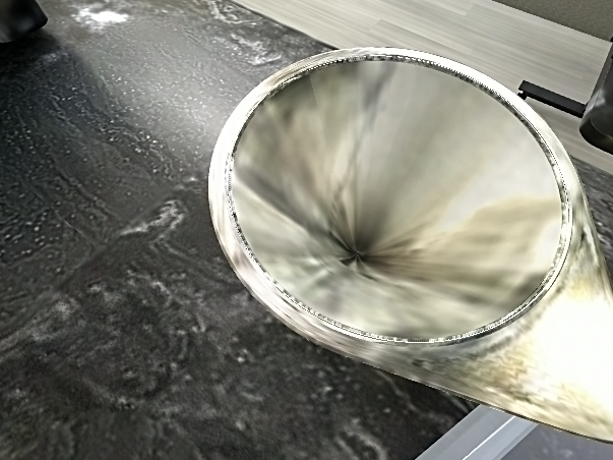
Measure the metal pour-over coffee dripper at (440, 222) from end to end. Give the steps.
True size ≈ 11.2 cm
Edge pixels: (216, 143), (611, 283)
Apparent size = √((611 − 216)² + (283 − 143)²) = 419 px
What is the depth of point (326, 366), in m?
0.140
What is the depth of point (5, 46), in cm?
24.1
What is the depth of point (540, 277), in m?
0.076
